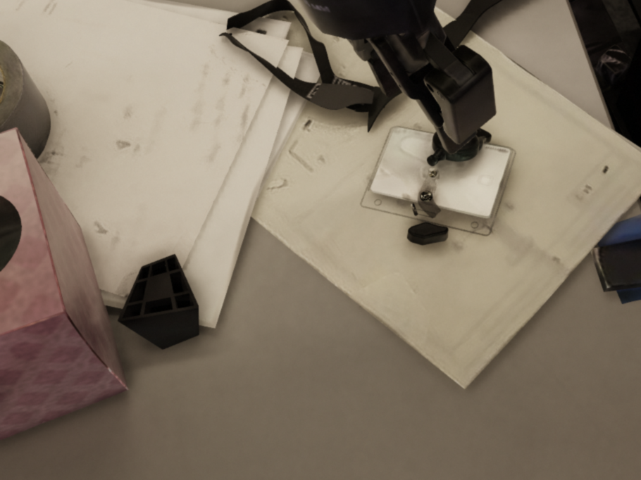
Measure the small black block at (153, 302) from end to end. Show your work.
Actual size ≈ 5.1 cm
Endpoints: (140, 268), (171, 346)
Size in the image = sqrt((171 - 140)^2 + (346 - 268)^2) = 84 px
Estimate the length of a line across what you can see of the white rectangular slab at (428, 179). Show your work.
Actual size ≈ 8.8 cm
Endpoints: (376, 162), (500, 203)
Size in the image = sqrt((500 - 376)^2 + (203 - 162)^2) = 131 px
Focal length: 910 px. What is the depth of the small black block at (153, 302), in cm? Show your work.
Distance from the camera = focal length * actual size / size in the image = 910 * 5.1 / 84 = 55.2 cm
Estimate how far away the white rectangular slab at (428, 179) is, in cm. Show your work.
Distance from the camera = focal length * actual size / size in the image = 910 * 8.8 / 131 = 61.1 cm
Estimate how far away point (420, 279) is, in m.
0.57
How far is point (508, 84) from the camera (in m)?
0.64
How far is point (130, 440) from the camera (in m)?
0.53
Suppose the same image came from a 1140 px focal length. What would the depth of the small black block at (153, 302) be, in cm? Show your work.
Distance from the camera = focal length * actual size / size in the image = 1140 * 5.1 / 84 = 69.2 cm
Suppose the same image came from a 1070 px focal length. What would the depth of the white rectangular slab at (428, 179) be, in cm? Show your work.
Distance from the camera = focal length * actual size / size in the image = 1070 * 8.8 / 131 = 71.9 cm
